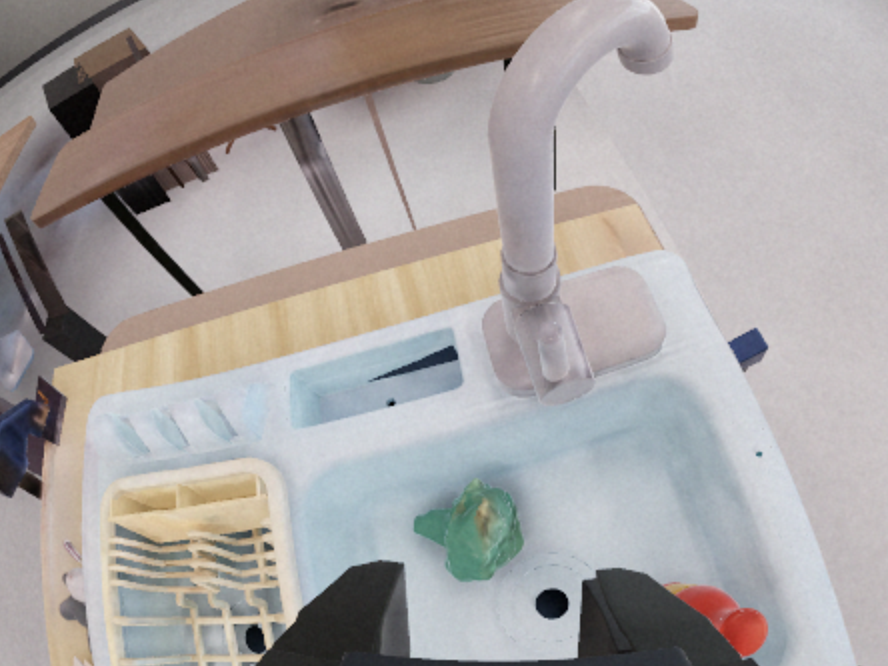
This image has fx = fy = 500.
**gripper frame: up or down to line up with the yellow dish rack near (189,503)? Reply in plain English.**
To aim directly at the yellow dish rack near (189,503), the end effector must shift, in its own frame, down.

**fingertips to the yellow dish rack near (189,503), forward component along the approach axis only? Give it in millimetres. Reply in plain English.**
The forward distance from the fingertips along the gripper's pointing direction to the yellow dish rack near (189,503) is 129 mm.

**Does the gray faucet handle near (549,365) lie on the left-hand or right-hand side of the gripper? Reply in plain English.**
With respect to the fingers, the gray faucet handle near (549,365) is located on the right.

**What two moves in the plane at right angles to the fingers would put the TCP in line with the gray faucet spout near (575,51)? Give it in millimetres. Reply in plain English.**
The alignment correction needed for the gray faucet spout near (575,51) in the end effector's frame is 20 mm to the right and 140 mm up.

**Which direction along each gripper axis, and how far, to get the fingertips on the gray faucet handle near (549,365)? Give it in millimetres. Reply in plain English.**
The hand-frame displacement from the fingertips to the gray faucet handle near (549,365) is 17 mm to the right, 53 mm up and 75 mm forward.

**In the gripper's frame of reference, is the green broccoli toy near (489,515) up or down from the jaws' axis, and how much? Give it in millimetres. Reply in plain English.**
The TCP, moving up or down in the gripper frame to center on the green broccoli toy near (489,515), needs to go 23 mm down.

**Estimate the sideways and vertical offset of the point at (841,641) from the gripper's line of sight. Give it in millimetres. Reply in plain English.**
To face the point at (841,641) head-on, the hand should translate 157 mm to the right and 86 mm down.

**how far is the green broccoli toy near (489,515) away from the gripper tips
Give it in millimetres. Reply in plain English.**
The distance from the fingertips to the green broccoli toy near (489,515) is 130 mm.

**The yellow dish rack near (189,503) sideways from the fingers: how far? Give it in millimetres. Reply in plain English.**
The left/right gap between the gripper fingers and the yellow dish rack near (189,503) measures 169 mm to the left.

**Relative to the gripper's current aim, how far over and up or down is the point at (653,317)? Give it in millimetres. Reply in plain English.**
To center the point at (653,317) on the tool axis, the gripper moves 76 mm to the right and 71 mm up.

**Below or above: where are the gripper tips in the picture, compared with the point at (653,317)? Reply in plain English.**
In the picture, the gripper tips are below the point at (653,317).

